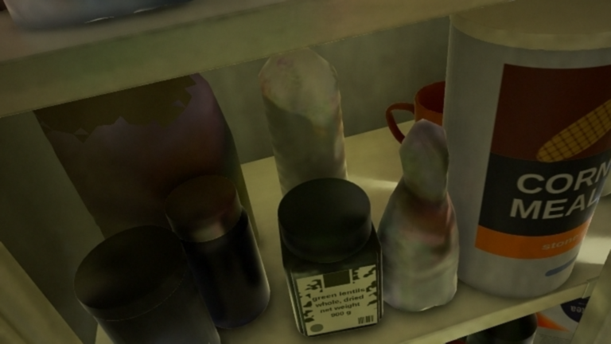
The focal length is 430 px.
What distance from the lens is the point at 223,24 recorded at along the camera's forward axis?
0.174 metres

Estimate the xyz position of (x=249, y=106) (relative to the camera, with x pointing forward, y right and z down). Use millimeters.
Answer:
(543, -71, -83)

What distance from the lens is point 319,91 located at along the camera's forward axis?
14.18 inches

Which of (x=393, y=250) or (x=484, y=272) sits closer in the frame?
(x=393, y=250)

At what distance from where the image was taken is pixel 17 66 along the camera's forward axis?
0.163 m

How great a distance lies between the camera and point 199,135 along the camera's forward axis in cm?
35.1

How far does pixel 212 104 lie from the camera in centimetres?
35.4

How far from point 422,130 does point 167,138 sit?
0.639 feet

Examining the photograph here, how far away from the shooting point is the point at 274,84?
1.190ft

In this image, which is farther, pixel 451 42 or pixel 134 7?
pixel 451 42

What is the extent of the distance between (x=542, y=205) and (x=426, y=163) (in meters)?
0.094

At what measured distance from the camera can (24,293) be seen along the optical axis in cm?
18.0

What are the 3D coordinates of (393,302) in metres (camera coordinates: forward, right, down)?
(0.378, 0.078, 0.115)

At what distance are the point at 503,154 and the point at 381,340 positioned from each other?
0.181m

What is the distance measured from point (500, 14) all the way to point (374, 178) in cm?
28.2

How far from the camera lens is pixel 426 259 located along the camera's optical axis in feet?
1.083

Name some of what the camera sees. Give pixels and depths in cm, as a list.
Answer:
- dark cylindrical container [167, 302]: 28.7 cm
- bottle-shaped container [418, 236]: 32.2 cm

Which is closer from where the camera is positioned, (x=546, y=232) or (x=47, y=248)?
(x=546, y=232)
